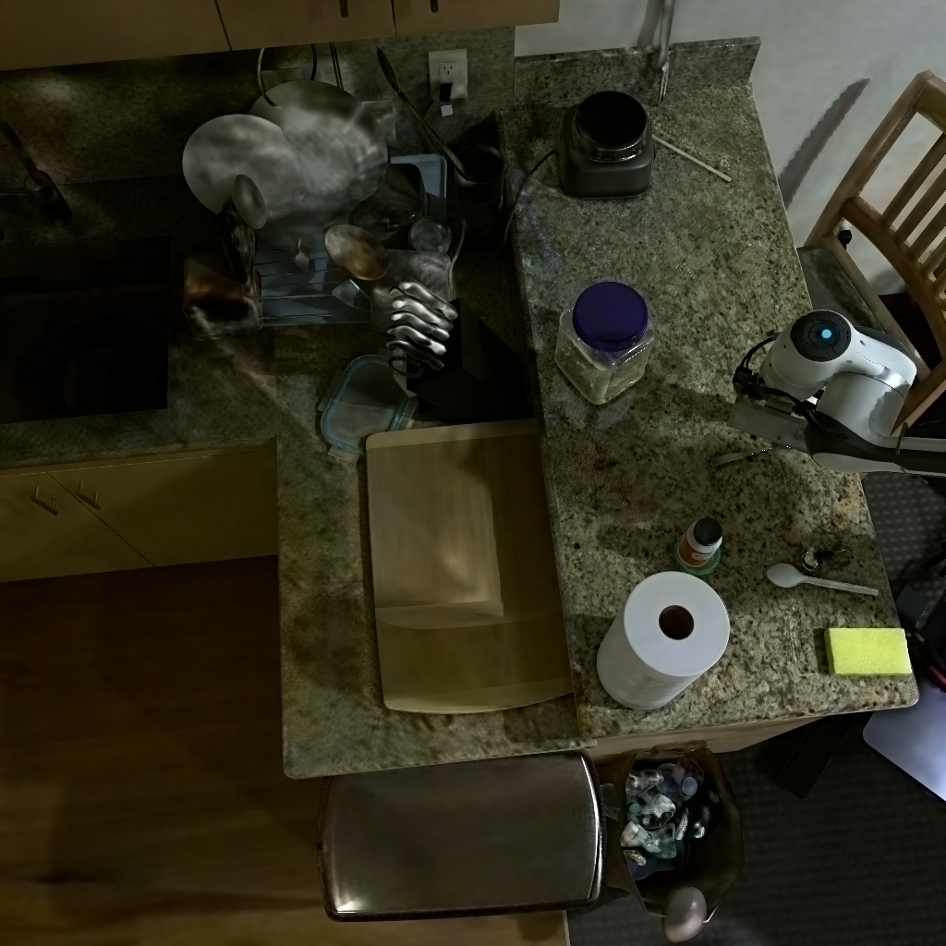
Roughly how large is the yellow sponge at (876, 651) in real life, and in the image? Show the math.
Actual size ≈ 11.7 cm
Edges: (825, 651), (908, 651)
Size in pixels = 908 - 825 = 83 px
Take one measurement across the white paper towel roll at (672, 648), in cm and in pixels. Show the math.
Actual size ≈ 12.7 cm
Edges: (617, 616), (708, 669)
Size in pixels = √((708 - 617)² + (669 - 616)²) = 105 px
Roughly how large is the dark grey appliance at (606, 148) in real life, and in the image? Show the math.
Actual size ≈ 18.4 cm
Edges: (603, 91), (609, 198)
Size in pixels = √((609 - 603)² + (198 - 91)²) = 107 px
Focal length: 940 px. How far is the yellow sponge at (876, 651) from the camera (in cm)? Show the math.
Distance from the camera = focal length · actual size / size in pixels = 940 · 11.7 / 83 = 132.5 cm
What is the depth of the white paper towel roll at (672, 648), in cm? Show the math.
Distance from the camera = focal length · actual size / size in pixels = 940 · 12.7 / 105 = 113.7 cm
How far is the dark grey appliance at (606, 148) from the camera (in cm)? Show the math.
Distance from the camera = focal length · actual size / size in pixels = 940 · 18.4 / 107 = 161.6 cm
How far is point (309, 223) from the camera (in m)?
1.74
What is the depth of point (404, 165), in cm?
176.5
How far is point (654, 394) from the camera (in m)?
1.57
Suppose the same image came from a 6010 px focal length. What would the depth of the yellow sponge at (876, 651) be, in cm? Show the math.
Distance from the camera = focal length · actual size / size in pixels = 6010 · 11.7 / 83 = 847.2 cm
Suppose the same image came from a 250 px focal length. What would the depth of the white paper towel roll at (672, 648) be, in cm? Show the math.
Distance from the camera = focal length · actual size / size in pixels = 250 · 12.7 / 105 = 30.2 cm
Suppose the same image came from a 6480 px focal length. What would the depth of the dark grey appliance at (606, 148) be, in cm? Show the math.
Distance from the camera = focal length · actual size / size in pixels = 6480 · 18.4 / 107 = 1114.3 cm
